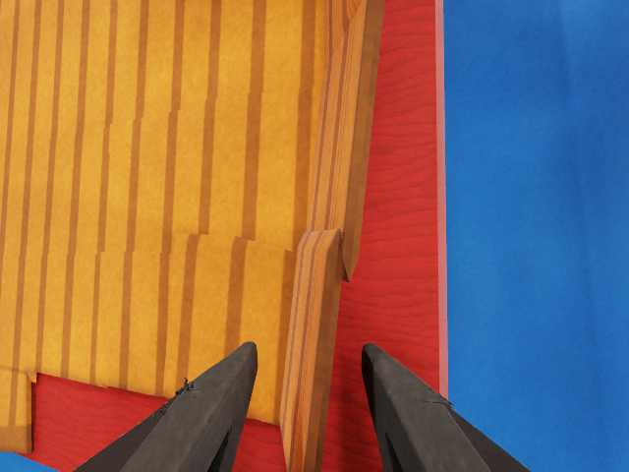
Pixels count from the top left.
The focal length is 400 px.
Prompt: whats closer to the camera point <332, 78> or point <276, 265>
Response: Point <332, 78>

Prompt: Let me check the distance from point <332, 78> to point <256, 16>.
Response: Approximately 7.2 cm

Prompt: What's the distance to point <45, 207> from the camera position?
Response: Approximately 24.8 cm

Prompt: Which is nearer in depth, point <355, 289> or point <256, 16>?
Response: Point <355, 289>

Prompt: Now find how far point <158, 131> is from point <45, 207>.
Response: Approximately 10.3 cm

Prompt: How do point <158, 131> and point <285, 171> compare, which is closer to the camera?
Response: Point <285, 171>

